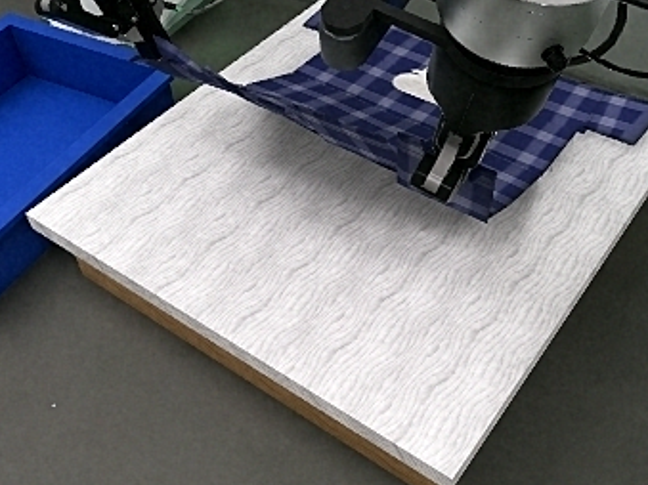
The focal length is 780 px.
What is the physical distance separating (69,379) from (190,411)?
12.2cm

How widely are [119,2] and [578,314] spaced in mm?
495

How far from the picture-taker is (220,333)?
62.9 centimetres

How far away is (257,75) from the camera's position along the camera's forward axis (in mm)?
872

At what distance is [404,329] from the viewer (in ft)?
2.045

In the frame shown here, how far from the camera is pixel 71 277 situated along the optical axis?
80.3 centimetres

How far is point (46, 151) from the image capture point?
0.937 m

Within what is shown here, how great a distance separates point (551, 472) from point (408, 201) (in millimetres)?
269

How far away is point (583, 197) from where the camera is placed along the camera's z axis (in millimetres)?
718

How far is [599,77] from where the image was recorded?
3.240ft

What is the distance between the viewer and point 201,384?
70.7 cm

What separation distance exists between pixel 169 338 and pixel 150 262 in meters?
0.096

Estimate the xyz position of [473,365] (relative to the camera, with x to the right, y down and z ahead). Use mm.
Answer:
(115, 96, 597)

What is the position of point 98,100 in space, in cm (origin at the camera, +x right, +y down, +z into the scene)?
(-28.9, -18.2, 100.4)
